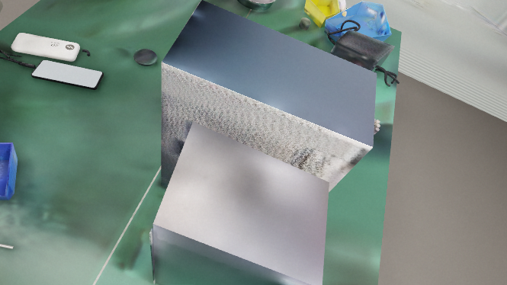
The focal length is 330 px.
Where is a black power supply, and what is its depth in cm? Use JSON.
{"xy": [360, 52], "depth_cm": 117.3}
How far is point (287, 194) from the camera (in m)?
0.49
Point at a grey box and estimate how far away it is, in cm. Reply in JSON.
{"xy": [245, 258], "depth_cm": 42.8}
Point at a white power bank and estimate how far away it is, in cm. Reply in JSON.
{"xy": [32, 46], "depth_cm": 91.7}
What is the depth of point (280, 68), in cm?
54.8
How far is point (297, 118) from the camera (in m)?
0.50
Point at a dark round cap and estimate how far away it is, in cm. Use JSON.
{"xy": [140, 54], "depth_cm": 101.2}
